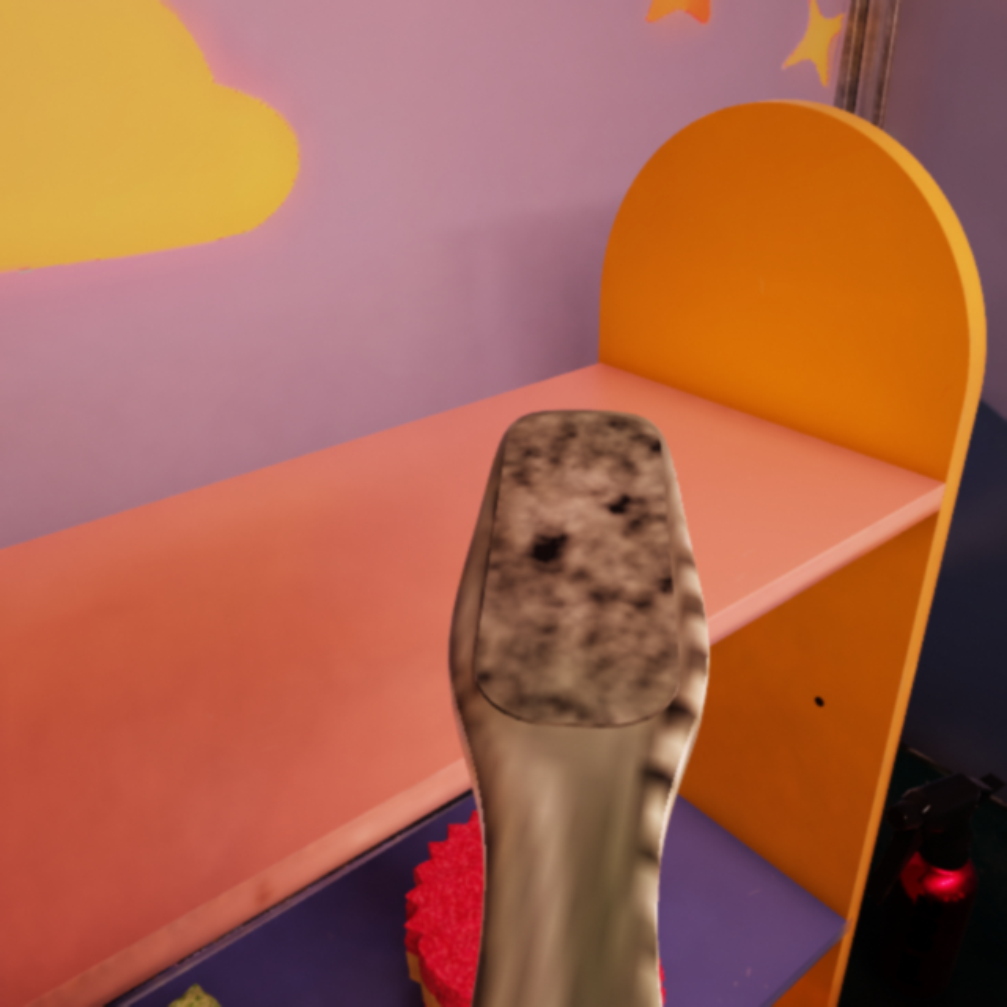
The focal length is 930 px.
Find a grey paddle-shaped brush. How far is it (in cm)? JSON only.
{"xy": [586, 803], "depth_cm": 11.8}
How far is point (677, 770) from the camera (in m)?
0.123
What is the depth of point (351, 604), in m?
0.307
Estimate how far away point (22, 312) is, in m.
0.415
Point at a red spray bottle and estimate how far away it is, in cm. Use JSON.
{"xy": [935, 903], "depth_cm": 56.3}
